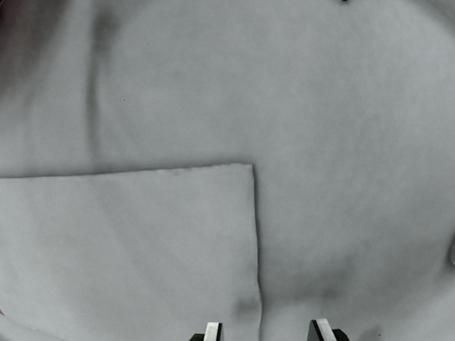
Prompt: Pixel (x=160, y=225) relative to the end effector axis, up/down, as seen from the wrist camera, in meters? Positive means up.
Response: +0.049

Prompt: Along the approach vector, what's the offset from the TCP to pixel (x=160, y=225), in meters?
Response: 0.017

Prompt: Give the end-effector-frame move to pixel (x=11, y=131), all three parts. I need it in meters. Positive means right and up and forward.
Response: [-0.140, +0.095, +0.012]

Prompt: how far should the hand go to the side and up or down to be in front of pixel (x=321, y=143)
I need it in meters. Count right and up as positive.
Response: [+0.023, +0.087]

